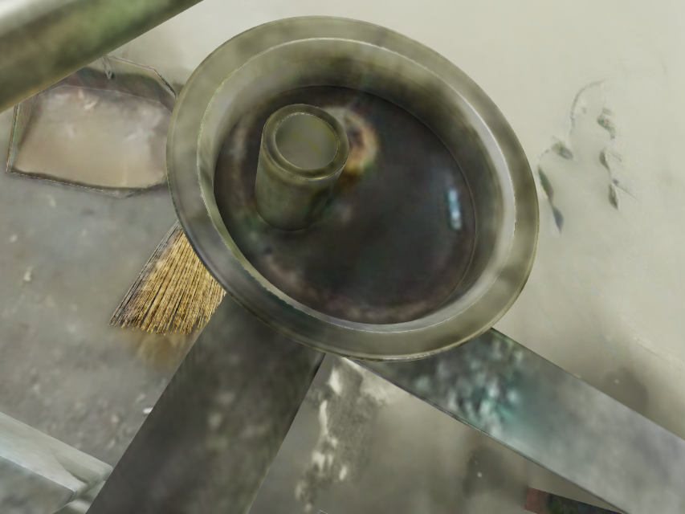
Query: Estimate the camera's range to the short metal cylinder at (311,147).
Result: 142 mm
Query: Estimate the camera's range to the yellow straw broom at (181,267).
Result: 828 mm
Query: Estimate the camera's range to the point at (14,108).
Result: 817 mm
